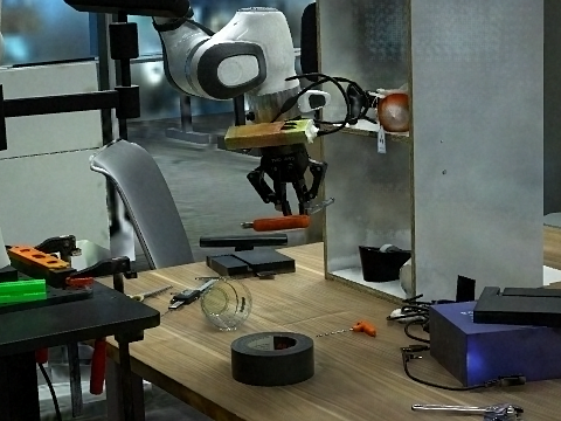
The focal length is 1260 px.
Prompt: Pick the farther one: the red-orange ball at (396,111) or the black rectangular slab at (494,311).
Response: the red-orange ball

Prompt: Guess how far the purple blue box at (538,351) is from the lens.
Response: 6.1 feet

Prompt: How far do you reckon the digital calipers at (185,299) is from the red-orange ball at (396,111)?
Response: 1.7 feet

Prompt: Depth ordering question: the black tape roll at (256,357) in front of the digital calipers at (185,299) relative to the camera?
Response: yes

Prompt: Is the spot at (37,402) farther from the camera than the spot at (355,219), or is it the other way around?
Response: the spot at (355,219)

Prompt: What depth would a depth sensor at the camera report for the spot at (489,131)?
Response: 7.5 feet

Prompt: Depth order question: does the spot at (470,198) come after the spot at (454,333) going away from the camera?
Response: yes

